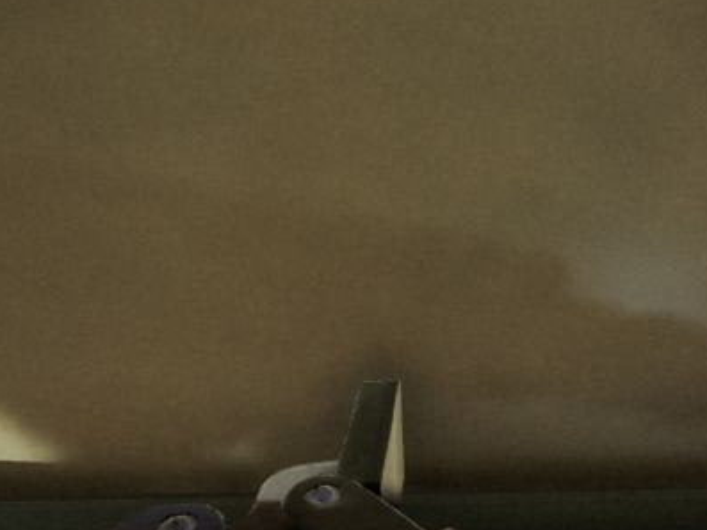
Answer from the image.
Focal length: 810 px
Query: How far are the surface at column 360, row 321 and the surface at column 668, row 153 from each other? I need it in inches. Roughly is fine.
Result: 3 inches
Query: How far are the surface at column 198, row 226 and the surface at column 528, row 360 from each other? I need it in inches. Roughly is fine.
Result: 3 inches
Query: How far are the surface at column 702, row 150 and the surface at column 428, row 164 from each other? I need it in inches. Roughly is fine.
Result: 2 inches
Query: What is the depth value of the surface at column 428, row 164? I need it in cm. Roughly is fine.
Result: 15 centimeters
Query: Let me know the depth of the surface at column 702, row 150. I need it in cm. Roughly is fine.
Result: 14 centimeters
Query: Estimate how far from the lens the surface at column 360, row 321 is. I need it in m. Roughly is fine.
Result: 0.16 meters
